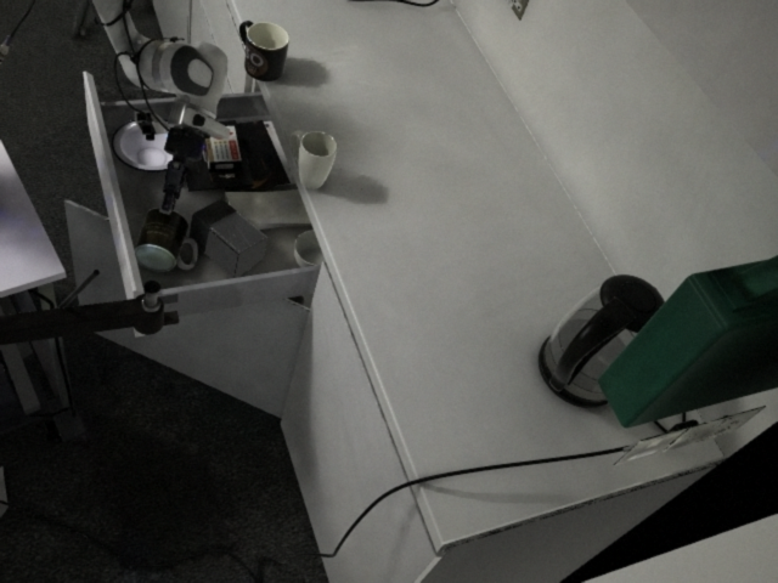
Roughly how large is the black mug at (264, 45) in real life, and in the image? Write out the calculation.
True span ≈ 12.7 cm
Edge pixels: (264, 21), (264, 81)
Apparent span = 81 - 21 = 60 px
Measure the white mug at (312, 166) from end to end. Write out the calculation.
True span ≈ 11.2 cm
Edge pixels: (311, 188), (314, 131)
Apparent span = √((314 - 311)² + (188 - 131)²) = 57 px
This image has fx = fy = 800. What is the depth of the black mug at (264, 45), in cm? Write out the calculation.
Distance = focal length × true span / apparent span = 800 × 12.7 / 60 = 169.3 cm
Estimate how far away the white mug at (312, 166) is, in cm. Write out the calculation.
Distance = focal length × true span / apparent span = 800 × 11.2 / 57 = 157.2 cm
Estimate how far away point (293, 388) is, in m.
1.94
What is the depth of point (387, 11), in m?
2.00
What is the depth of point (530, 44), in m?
1.79
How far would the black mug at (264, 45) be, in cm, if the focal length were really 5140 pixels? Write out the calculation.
Distance = focal length × true span / apparent span = 5140 × 12.7 / 60 = 1088.0 cm
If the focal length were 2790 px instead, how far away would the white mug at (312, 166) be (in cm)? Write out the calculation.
Distance = focal length × true span / apparent span = 2790 × 11.2 / 57 = 548.2 cm
